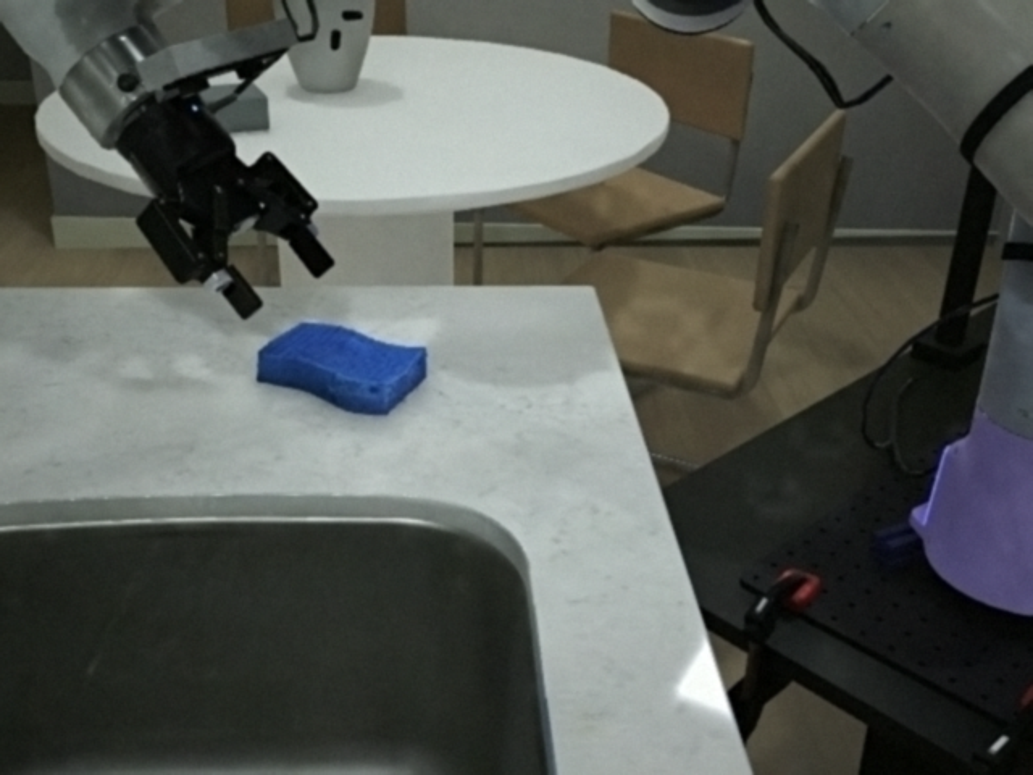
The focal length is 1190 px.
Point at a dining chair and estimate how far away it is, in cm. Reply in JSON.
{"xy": [719, 354], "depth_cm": 205.7}
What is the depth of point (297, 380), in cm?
89.6
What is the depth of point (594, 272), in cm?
237.6
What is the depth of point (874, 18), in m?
0.79
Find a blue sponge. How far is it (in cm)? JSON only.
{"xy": [318, 368], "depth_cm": 87.7}
